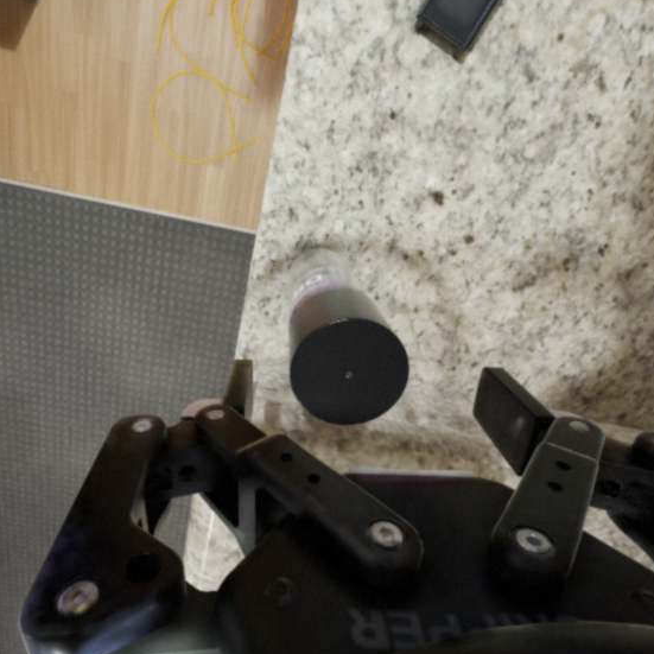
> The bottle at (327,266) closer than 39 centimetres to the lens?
yes
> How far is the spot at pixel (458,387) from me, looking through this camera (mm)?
The range from the camera to the spot at pixel (458,387) is 389 millimetres.
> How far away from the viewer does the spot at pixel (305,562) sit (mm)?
From the lens, the spot at pixel (305,562) is about 73 millimetres away.
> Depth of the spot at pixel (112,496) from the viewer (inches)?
Measured from the camera, the spot at pixel (112,496) is 3.1 inches away.
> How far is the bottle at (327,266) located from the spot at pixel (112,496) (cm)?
As the crow flies, the bottle at (327,266) to the spot at pixel (112,496) is 20.4 centimetres.
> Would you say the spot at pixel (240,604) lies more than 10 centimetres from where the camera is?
no
